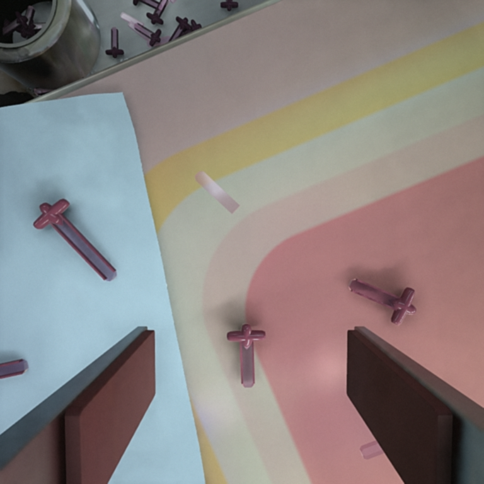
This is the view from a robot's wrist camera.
Question: I wonder which is closer to the gripper fingertips, the small crimson peg at (17, 368) or the spot at pixel (57, 28).
A. the spot at pixel (57, 28)
B. the small crimson peg at (17, 368)
Answer: B

Question: To get my fingers lined up with the spot at pixel (423, 1), which way and how far do I move sideways?
A. 80 millimeters to the left
B. 80 millimeters to the right
Answer: B

Question: I need the distance between the fingertips and the spot at pixel (254, 331).
A. 13 millimeters
B. 29 millimeters
Answer: B

Question: Would the hand remain short of the spot at pixel (423, 1) following a 50 millimeters forward move along its axis?
A. Yes
B. No
Answer: B

Question: For pointing straight at the spot at pixel (423, 1), is the needed shift up or down in the camera frame?
A. down
B. up
Answer: B

